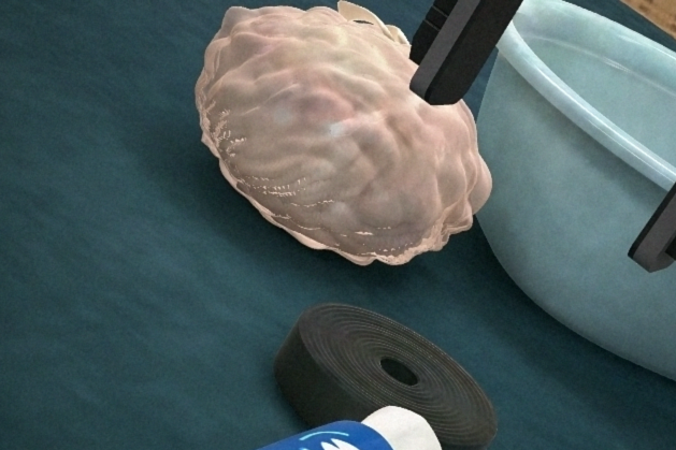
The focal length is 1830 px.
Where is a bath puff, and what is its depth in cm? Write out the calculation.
Location: (345, 117)
Endpoints: (228, 9), (441, 248)
Apparent span = √((441 - 228)² + (248 - 9)²) = 320 px
Real span ≈ 13.4 cm
Distance from the camera = focal length × real span / apparent span = 1830 × 13.4 / 320 = 76.6 cm
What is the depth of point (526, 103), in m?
0.81
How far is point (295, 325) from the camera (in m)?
0.62
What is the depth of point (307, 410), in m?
0.60
